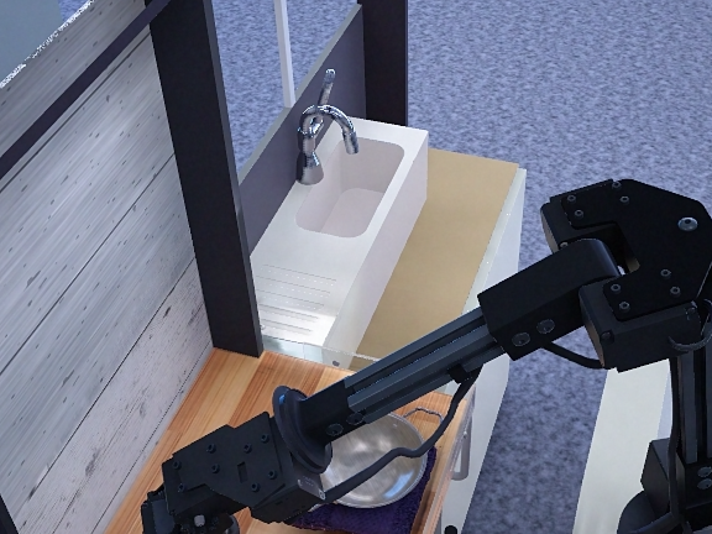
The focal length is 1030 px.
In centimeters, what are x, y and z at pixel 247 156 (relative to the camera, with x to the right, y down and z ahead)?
(-21.9, -22.5, 208.7)

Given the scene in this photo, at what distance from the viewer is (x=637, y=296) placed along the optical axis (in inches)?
18.64

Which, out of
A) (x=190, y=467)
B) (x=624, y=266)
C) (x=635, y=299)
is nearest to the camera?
(x=635, y=299)

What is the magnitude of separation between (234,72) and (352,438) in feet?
5.162

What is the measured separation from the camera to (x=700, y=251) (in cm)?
48.3

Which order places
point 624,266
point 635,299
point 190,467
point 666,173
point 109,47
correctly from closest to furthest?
point 635,299, point 624,266, point 190,467, point 109,47, point 666,173

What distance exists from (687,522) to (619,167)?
4.714 feet

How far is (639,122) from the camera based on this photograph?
2122 millimetres

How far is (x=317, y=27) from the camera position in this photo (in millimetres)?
2445

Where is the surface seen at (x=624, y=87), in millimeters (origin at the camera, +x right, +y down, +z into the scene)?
(584, -390, 2219)

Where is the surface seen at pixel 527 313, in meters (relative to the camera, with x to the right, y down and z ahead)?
(0.084, 0.023, 0.502)

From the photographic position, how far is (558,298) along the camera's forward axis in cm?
49.7

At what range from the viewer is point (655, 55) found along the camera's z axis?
230.7 centimetres

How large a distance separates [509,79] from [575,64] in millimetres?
161

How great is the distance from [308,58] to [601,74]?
0.658 metres

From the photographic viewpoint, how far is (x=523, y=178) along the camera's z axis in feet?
4.251

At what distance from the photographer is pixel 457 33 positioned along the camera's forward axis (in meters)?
2.402

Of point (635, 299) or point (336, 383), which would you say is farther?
point (336, 383)

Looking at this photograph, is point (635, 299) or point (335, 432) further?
point (335, 432)

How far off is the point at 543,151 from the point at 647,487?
4.603 ft

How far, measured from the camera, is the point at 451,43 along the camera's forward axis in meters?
2.372

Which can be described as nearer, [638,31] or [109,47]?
[109,47]

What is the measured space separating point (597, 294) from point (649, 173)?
1597mm
